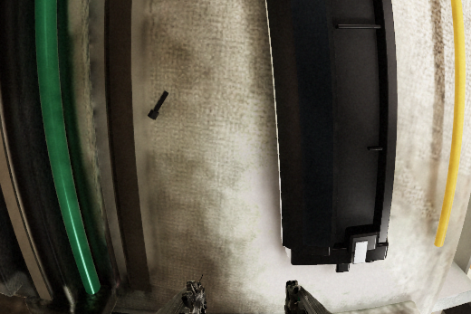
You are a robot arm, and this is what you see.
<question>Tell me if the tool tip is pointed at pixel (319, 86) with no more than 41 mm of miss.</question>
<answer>No</answer>
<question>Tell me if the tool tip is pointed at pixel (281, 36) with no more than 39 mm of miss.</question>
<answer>No</answer>
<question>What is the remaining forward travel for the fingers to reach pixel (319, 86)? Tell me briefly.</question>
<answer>48 mm or so.</answer>
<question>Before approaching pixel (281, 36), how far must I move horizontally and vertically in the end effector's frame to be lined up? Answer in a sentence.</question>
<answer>Shift 14 mm to the right and 82 mm up.</answer>
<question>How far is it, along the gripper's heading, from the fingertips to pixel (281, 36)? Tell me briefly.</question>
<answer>Approx. 56 mm.</answer>
